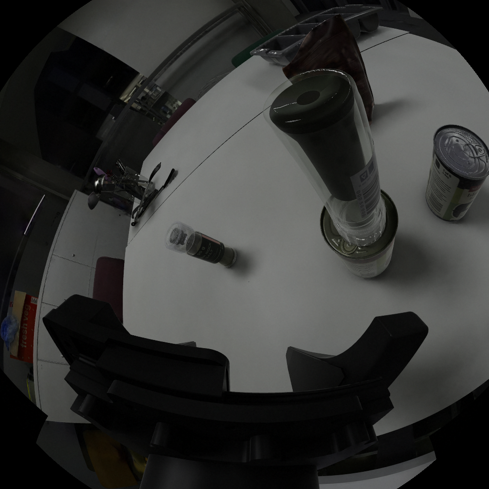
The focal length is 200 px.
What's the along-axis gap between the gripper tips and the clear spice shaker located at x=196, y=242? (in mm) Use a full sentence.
The fingertips would draw level with the clear spice shaker located at x=196, y=242 after a forward move of 181 mm.

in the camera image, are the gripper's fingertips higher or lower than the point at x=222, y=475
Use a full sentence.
The gripper's fingertips are higher in the camera image.

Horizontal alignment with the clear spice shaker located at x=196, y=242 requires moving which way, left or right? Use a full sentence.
The clear spice shaker located at x=196, y=242 is positioned to the gripper's left.

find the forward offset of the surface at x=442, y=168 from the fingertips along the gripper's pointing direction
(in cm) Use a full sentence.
The along-axis distance from the fingertips to the surface at x=442, y=168 works out to 3.5 cm.

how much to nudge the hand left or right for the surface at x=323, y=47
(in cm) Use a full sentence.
Taken left-right from the claw, the surface at x=323, y=47 is located 11.4 cm to the right.

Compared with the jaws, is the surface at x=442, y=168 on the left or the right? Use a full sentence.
To center on the surface at x=442, y=168, the arm must translate right.

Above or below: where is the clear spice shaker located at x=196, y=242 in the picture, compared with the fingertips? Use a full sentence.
The clear spice shaker located at x=196, y=242 appears above the fingertips in the picture.

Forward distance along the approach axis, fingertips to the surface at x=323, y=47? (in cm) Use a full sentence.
In the gripper's forward direction, the gap from the tips to the surface at x=323, y=47 measures 15.8 cm.

